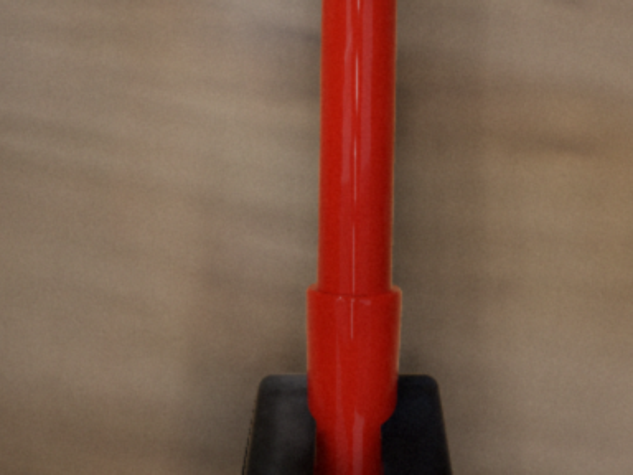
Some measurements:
How far does the camera sit from point 48,132? In millimeters, please.
Around 108 millimetres

Depth-wise, the red marker at 371,42 or point 135,121: which comes first?
The red marker at 371,42

Please compute the straight-line distance between the red marker at 371,42 and point 135,121. In millimeters, please.
Around 36 millimetres

what depth is point 274,111 at
In millimeters, please.
Around 107 millimetres

What's the distance between point 459,277 and point 274,111? In millimeters, please.
Around 32 millimetres

Point 566,272: less than 87 millimetres from camera?
No

How far back from the lens is point 401,86? In millimeters, please.
Around 106 millimetres

